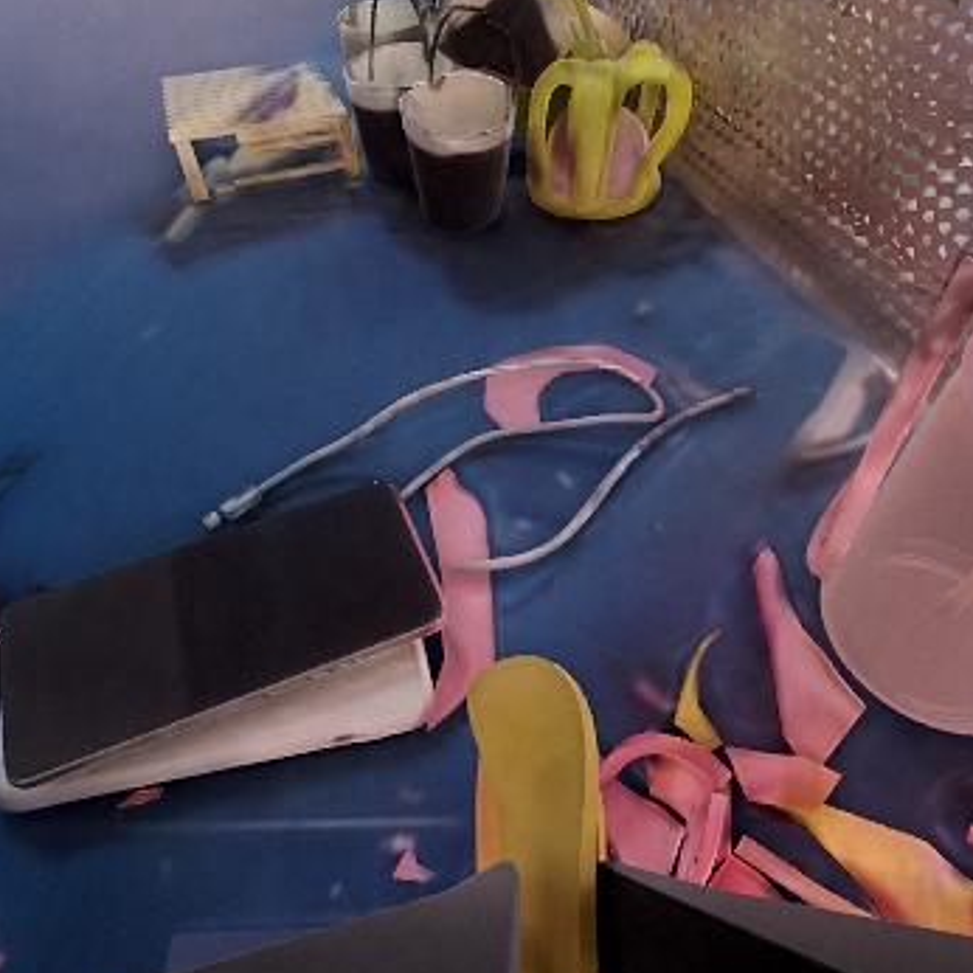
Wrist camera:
| planar fingertip move to the white charging cable @ (243, 501) | Left by 118 mm; up by 62 mm. |
| planar fingertip move to the black smartphone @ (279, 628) | Left by 85 mm; up by 14 mm. |
| planar fingertip move to the pink water bottle @ (926, 628) | Right by 128 mm; up by 20 mm. |
| end effector approach distance the pink water bottle @ (926, 628) | 120 mm. |
